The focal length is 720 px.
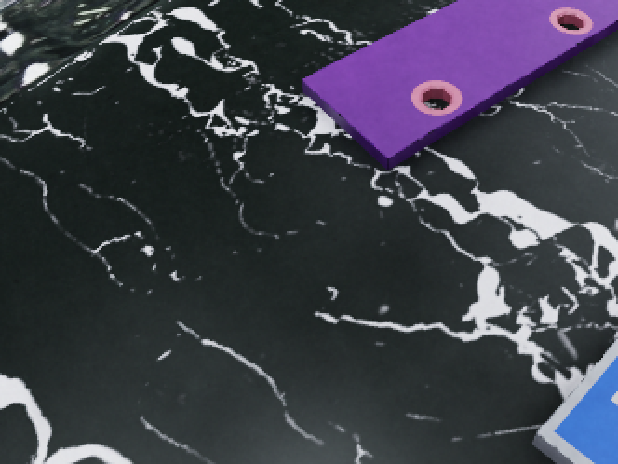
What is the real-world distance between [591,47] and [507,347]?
134 mm

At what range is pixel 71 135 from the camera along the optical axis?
251mm

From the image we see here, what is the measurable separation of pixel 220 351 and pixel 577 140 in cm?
13.3

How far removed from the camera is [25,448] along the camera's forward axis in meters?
0.181

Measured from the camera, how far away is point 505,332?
0.616 feet

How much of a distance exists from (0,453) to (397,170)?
14.6 centimetres

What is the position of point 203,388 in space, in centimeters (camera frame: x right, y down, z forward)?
(-2.8, 4.1, 18.7)

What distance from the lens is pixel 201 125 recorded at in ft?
0.808

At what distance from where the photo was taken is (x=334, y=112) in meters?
0.237

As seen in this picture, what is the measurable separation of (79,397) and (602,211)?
16.2 cm

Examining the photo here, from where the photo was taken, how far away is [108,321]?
0.203m

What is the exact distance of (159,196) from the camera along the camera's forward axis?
0.751 feet

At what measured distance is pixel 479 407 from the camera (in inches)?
6.93

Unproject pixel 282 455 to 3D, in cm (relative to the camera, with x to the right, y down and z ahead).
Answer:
(-0.7, 5.6, 17.4)

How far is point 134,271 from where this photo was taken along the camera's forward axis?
0.212 meters

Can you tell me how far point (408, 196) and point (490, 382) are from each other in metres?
0.066

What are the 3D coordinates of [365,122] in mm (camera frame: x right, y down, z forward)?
(18, -35, 231)

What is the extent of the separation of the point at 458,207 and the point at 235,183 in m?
0.071
